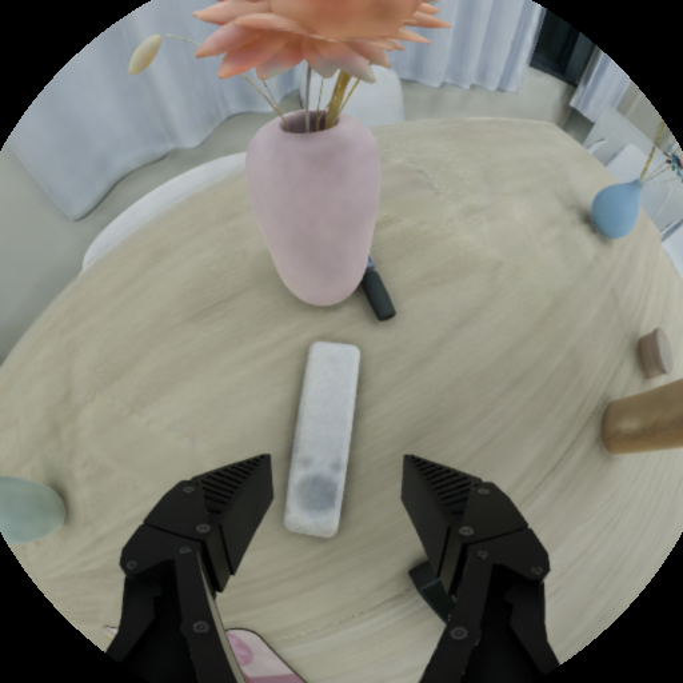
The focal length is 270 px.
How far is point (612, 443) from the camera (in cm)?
16.0
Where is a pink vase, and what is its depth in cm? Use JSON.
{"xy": [310, 206], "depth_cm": 10.7}
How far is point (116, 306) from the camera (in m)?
0.231
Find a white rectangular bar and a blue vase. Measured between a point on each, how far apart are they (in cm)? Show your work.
White rectangular bar: pixel (316, 404), depth ≈ 18.5 cm
Blue vase: pixel (618, 220), depth ≈ 22.3 cm
Offset across the image ≈ 49.7 cm
Depth offset = 22.3 - 18.5 = 3.8 cm
Distance = √(offset across the image² + depth offset²) = √(49.7² + 3.8²) = 49.8 cm
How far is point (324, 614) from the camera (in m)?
0.137
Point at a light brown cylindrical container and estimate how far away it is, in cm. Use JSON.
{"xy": [631, 419], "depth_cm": 14.0}
